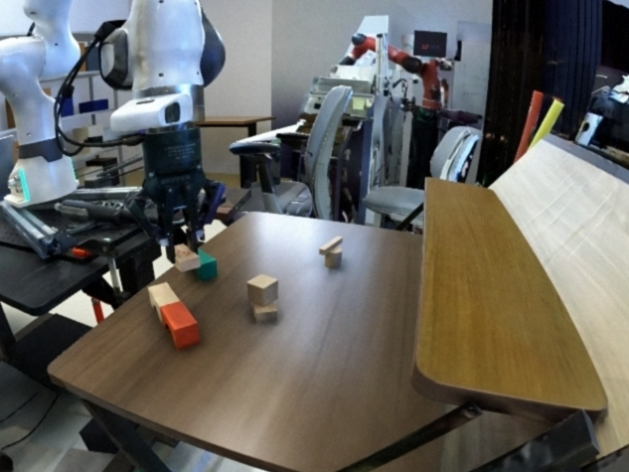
How far does the camera sit from the red building block located at 183,333?
=> 41.4 centimetres.
How far does the camera sit from the spot at pixel 123,377?
=> 36.4 centimetres.
How far does the camera sit from the spot at pixel 26,42?
=> 57.5 centimetres.
How far does the camera sit from the spot at pixel 151,120?
=> 35.1 centimetres.
How far does the camera sit from the spot at pixel 319,429?
=> 32.1 centimetres.
